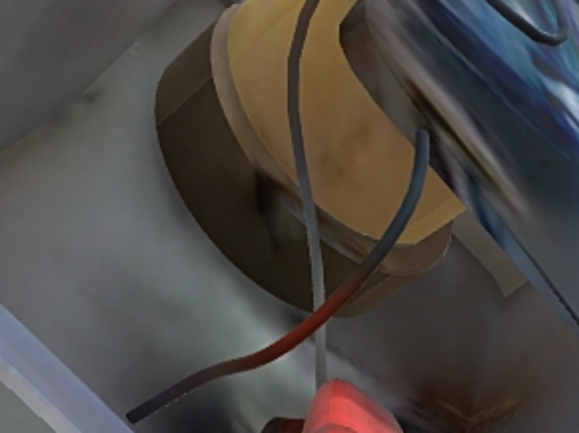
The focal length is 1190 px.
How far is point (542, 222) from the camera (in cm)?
25.4
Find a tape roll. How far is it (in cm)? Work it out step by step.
Pixel: (236, 156)
Opposite edges: (194, 40), (263, 289)
Apparent span = sqrt((263 - 194)^2 + (289 - 40)^2) = 258 px
True span ≈ 6.8 cm
Distance from the camera = focal length * true span / apparent span = 1190 * 6.8 / 258 = 31.4 cm
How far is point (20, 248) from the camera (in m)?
0.25
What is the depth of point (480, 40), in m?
0.28
